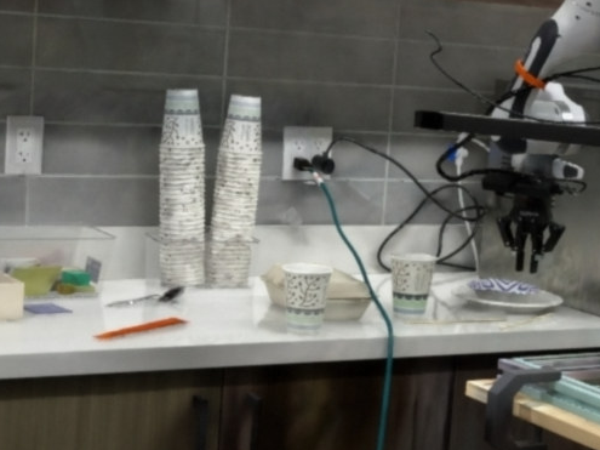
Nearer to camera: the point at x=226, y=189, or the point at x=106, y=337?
the point at x=106, y=337
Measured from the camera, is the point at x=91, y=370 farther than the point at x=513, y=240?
no
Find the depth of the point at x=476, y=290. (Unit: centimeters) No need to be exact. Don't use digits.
two hundred ninety-two centimetres
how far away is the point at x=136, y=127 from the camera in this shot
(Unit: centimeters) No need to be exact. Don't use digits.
two hundred ninety-four centimetres
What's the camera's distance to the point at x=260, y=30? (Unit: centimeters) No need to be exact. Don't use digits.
three hundred three centimetres
